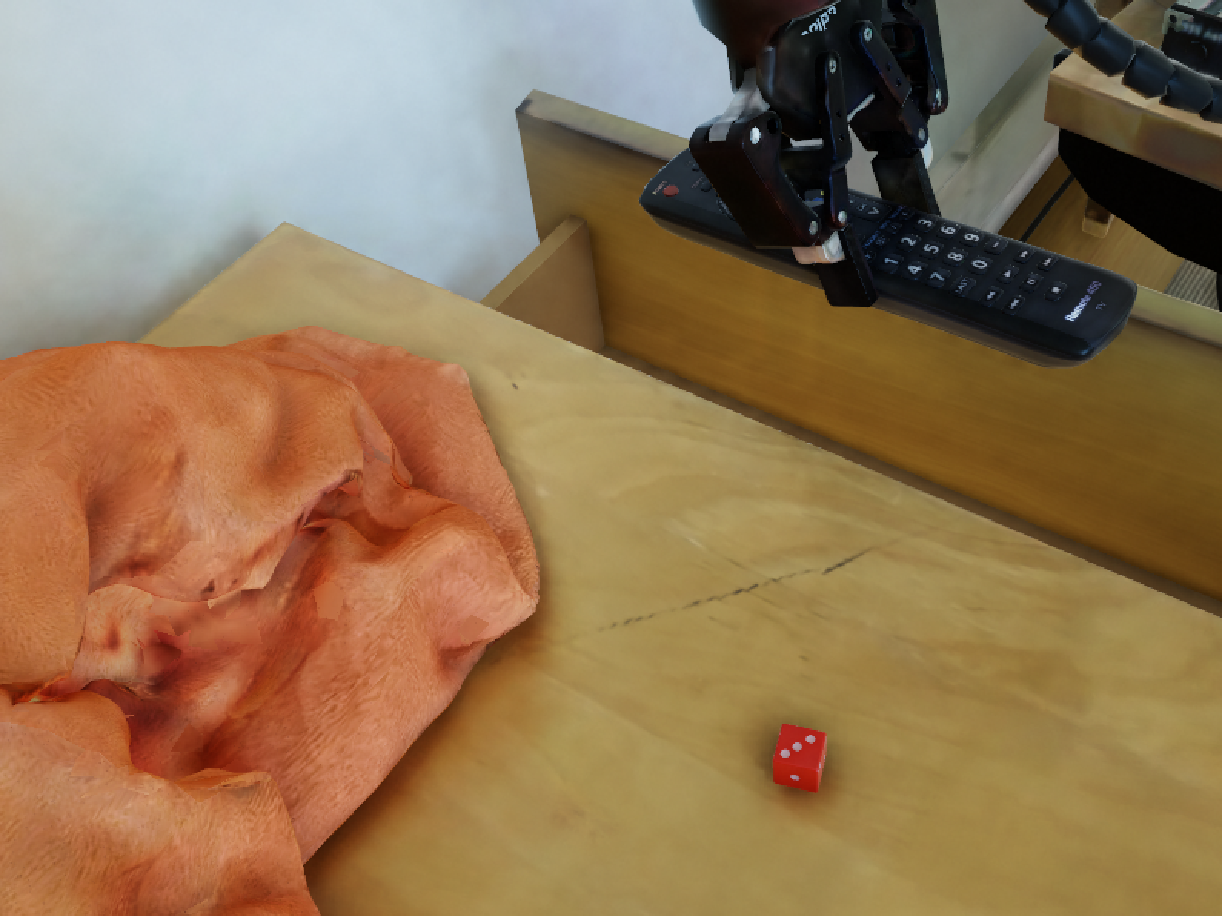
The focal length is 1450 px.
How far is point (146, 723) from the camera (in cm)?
48.8
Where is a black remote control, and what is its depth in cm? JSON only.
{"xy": [1027, 302], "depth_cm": 56.1}
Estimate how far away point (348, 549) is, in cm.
49.9
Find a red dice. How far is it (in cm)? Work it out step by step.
Position in the image: (793, 746)
Edges: (793, 786), (806, 728)
Size in the image = √((806 − 793)² + (786 − 728)²) = 59 px
Real size ≈ 2.0 cm
Distance from the camera = focal length × real size / size in the image = 1450 × 2.0 / 59 = 49.2 cm
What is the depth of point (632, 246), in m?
0.864
